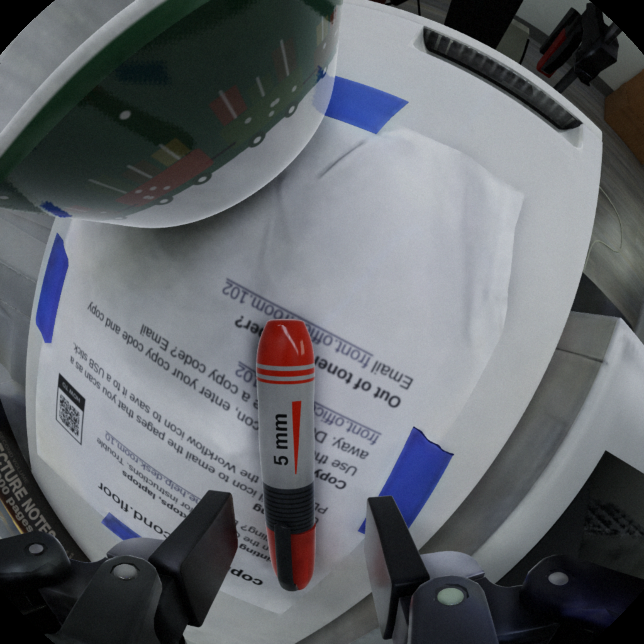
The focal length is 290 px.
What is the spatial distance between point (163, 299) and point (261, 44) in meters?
0.104

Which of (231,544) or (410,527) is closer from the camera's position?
(231,544)

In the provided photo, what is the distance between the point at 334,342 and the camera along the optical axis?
0.346 ft

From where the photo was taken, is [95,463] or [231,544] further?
[95,463]

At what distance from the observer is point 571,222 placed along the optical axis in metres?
0.093

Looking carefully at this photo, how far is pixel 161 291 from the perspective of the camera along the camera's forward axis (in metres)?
0.109

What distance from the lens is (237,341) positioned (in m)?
0.107

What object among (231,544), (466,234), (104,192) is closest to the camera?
(104,192)

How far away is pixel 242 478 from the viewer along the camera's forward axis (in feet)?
0.371

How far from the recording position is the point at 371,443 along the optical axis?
108 mm

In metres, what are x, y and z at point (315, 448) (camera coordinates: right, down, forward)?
(-0.003, 0.051, 0.108)

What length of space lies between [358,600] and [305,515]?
0.334ft

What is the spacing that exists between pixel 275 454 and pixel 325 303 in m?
0.057

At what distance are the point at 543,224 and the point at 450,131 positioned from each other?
2.24 inches

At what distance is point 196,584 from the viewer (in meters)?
0.038

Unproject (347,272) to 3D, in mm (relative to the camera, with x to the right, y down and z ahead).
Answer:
(9, -18, 103)

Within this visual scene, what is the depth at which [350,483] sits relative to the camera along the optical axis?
0.110 metres
